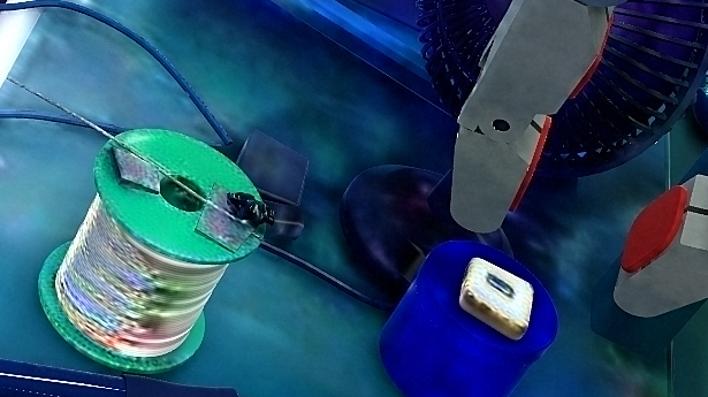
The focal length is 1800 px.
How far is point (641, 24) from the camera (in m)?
0.683
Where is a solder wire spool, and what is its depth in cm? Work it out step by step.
Position in the image: (130, 283)
Edge pixels: (74, 348), (147, 129)
Size in pixels = √((147 − 74)² + (348 − 129)²) = 231 px
Physical size ≈ 8.6 cm
Distance from the camera = focal length × physical size / size in pixels = 1800 × 8.6 / 231 = 67.0 cm
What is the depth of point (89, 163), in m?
0.748
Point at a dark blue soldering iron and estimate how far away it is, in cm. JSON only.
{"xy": [10, 388], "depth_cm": 62.0}
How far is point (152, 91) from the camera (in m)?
0.803
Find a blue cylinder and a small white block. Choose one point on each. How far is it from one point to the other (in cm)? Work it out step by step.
Blue cylinder: pixel (472, 371), depth ≈ 70.3 cm
Small white block: pixel (489, 299), depth ≈ 70.1 cm
Offset across the image ≈ 2.9 cm
Depth offset = 70.3 − 70.1 = 0.2 cm
Distance = √(offset across the image² + depth offset²) = √(2.9² + 0.2²) = 2.9 cm
